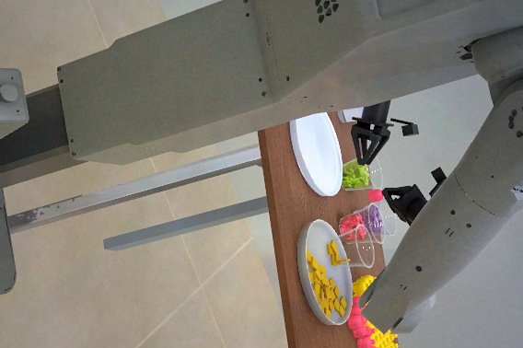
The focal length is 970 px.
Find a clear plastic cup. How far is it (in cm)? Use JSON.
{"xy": [357, 254], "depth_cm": 211.0}
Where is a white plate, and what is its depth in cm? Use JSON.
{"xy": [325, 168], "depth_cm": 226.5}
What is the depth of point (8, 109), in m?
1.490
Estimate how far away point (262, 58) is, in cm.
149.3
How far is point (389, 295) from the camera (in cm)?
157.0
